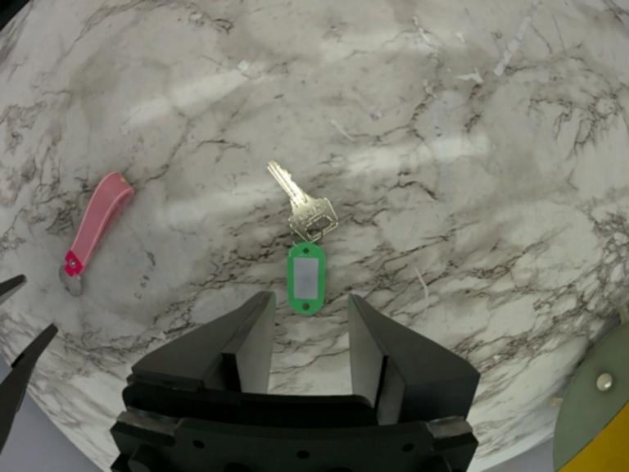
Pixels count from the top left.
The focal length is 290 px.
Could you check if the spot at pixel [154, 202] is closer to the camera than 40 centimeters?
yes

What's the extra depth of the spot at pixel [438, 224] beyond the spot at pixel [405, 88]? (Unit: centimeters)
2.6 centimeters

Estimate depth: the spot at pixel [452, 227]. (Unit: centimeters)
16.5 centimeters

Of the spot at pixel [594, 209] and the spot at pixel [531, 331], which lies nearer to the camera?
the spot at pixel [594, 209]

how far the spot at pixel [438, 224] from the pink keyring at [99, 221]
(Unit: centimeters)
21.0 centimeters

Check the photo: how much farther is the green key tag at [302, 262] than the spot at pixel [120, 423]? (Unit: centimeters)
12.2 centimeters

